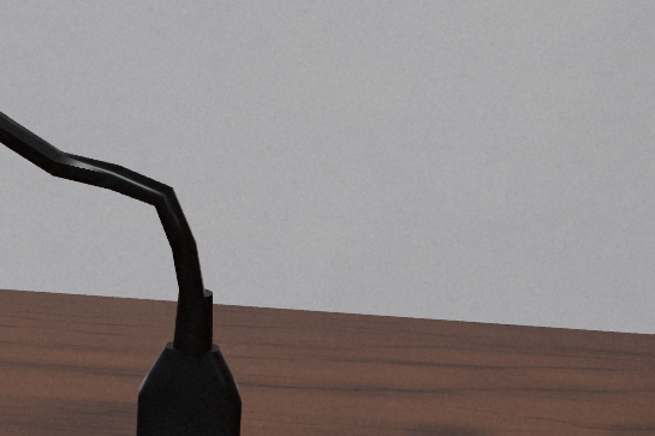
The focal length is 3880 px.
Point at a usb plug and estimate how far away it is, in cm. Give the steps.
Position in the image: (170, 435)
Edges: (137, 405), (241, 410)
Span in the image = √((241 - 137)² + (410 - 405)²) = 104 px
Real span ≈ 1.6 cm
Distance = focal length · real span / span in the image = 3880 · 1.6 / 104 = 59.7 cm
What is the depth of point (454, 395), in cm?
83.0
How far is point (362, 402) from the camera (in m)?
0.824
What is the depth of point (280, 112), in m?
0.864
